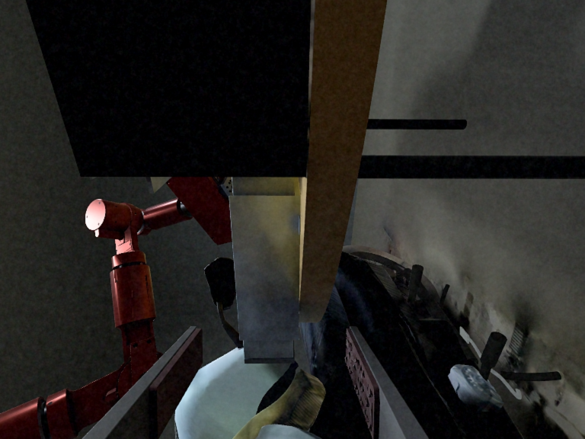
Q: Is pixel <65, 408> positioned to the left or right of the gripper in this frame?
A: left
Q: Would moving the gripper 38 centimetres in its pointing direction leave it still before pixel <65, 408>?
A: no
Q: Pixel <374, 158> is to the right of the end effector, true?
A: yes
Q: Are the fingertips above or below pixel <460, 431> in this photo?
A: above
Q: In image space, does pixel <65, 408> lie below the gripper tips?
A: yes
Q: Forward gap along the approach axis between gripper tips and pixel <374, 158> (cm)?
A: 34.2
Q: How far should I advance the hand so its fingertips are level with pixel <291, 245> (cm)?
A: 4.5
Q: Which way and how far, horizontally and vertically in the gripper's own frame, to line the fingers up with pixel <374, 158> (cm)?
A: 14.6 to the right and 15.6 up
